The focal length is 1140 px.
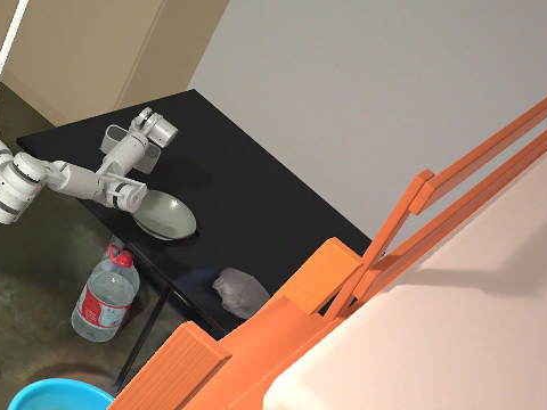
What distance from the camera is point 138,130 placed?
3.101m

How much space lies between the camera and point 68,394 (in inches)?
124.76

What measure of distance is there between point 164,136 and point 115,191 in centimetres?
27.3

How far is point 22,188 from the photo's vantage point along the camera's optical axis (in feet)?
8.468

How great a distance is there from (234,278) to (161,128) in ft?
1.602

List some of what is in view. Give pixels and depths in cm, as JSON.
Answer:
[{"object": "pale bowl", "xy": [155, 221], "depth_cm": 330.8}, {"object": "clear plastic water bottle", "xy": [103, 305], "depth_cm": 380.0}]

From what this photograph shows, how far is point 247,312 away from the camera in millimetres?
3165

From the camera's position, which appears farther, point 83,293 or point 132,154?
point 83,293

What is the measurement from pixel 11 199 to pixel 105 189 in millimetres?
317

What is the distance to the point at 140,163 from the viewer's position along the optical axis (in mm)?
3228

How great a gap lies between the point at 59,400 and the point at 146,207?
59.9cm

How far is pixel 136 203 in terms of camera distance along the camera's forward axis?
287.9cm

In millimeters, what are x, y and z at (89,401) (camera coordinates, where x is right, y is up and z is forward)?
(-514, -549, 3183)

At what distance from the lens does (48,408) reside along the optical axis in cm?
315.6

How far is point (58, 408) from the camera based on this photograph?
3172mm

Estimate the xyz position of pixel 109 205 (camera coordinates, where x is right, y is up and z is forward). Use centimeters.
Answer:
(-41.6, -0.1, 289.6)

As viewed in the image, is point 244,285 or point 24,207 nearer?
point 24,207

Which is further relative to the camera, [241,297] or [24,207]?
[241,297]
